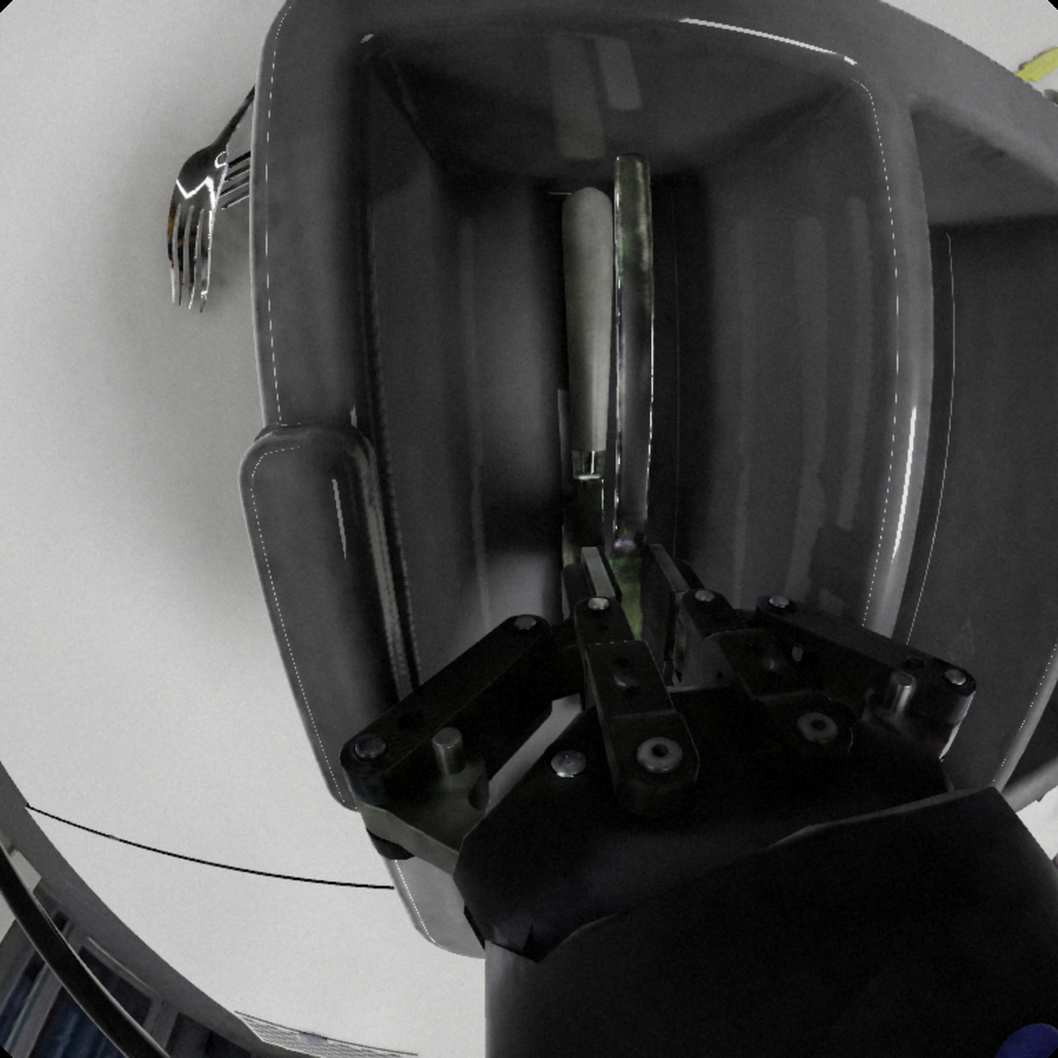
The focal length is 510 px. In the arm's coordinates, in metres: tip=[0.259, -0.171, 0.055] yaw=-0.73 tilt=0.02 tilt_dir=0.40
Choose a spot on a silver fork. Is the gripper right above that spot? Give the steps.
Silver fork: pixel (208, 181)
Where the gripper would land: (602, 541)
Offset right in the picture ≈ -0.139 m
Offset up in the picture ≈ 0.154 m
Picture right, in the arm's axes = (cos(yaw), sin(yaw)) = (cos(-0.73), sin(-0.73)) = (0.745, -0.667)
Picture up, in the arm's axes = (-sin(yaw), cos(yaw)) = (0.667, 0.745)
Move = offset right * picture right + offset up * picture up = -0.139 * (0.745, -0.667) + 0.154 * (0.667, 0.745) = (-0.001, 0.207) m
Goal = tip + move = (0.259, -0.171) + (-0.001, 0.207) = (0.258, 0.036) m
Length of the move = sqrt((-0.001)^2 + 0.207^2) = 0.207 m
Lined up (within 0.02 m)? 0.207 >= 0.02, so no
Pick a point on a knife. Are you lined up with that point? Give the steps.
Knife: pixel (586, 325)
Where the gripper would land: (602, 541)
Offset right in the picture ≈ -0.006 m
Offset up in the picture ≈ 0.082 m
Picture right, in the arm's axes = (cos(yaw), sin(yaw)) = (cos(-0.73), sin(-0.73)) = (0.745, -0.667)
Picture up, in the arm's axes = (-sin(yaw), cos(yaw)) = (0.667, 0.745)
Move = offset right * picture right + offset up * picture up = -0.006 * (0.745, -0.667) + 0.082 * (0.667, 0.745) = (0.050, 0.065) m
Goal = tip + move = (0.259, -0.171) + (0.050, 0.065) = (0.309, -0.106) m
Length of the move = sqrt(0.050^2 + 0.065^2) = 0.082 m
Lined up (within 0.02 m)? 0.082 >= 0.02, so no
